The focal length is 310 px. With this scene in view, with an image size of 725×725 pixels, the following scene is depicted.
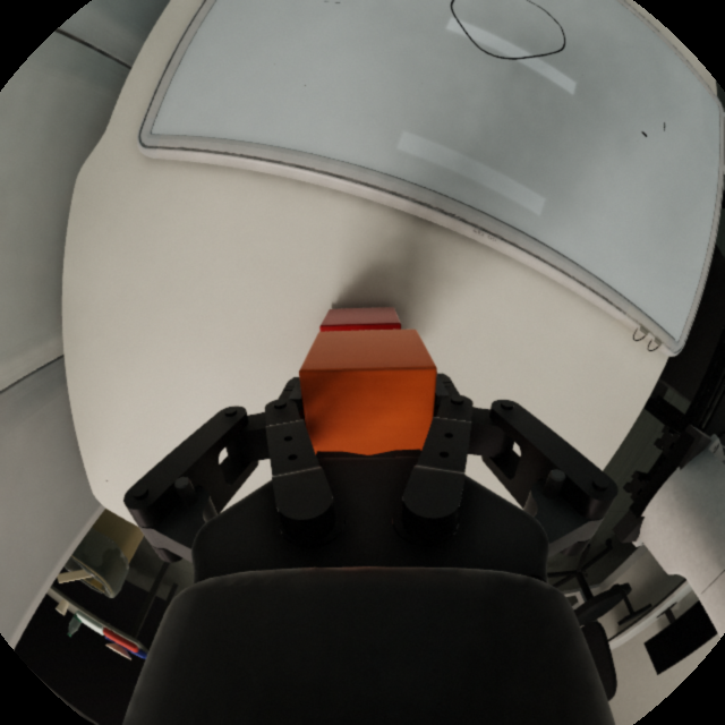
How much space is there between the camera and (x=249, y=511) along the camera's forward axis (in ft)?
0.215

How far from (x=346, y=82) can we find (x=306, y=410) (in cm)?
22.0

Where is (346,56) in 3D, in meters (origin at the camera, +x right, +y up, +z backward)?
(-0.012, 0.222, -0.148)

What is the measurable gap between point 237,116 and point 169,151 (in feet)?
0.201

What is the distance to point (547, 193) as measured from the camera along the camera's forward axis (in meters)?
0.183

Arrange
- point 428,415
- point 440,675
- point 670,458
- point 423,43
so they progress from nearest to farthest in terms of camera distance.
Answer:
point 440,675
point 428,415
point 423,43
point 670,458

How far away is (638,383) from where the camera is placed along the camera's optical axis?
0.256 m

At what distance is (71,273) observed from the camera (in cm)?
21.8

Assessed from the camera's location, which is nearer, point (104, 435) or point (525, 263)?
point (525, 263)

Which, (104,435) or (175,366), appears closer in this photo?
(175,366)

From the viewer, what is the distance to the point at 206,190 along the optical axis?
199 mm

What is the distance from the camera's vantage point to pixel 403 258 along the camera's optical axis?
0.220m

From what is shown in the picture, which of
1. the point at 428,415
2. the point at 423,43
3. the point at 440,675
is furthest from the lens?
the point at 423,43

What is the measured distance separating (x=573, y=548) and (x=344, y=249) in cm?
21.9

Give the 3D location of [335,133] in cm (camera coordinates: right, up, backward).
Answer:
(-1.8, 15.7, -17.3)

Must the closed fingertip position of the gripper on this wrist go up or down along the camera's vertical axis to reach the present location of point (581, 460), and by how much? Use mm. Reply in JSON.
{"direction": "down", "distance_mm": 17}

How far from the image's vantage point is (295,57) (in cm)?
14.7

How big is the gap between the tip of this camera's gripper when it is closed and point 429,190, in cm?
14.0

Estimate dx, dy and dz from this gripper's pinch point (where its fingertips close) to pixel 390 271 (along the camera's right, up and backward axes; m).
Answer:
(0.017, 0.080, -0.070)

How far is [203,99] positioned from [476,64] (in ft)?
0.687

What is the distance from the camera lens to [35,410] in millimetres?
246

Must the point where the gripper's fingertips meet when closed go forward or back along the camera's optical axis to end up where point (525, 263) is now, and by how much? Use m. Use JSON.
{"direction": "forward", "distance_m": 0.058}

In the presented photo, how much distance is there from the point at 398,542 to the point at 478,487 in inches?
1.04

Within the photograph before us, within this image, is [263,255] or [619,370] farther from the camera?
[619,370]

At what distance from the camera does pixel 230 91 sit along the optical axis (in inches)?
6.15

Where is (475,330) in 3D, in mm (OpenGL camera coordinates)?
(91, 26, -239)

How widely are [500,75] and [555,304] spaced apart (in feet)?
0.643
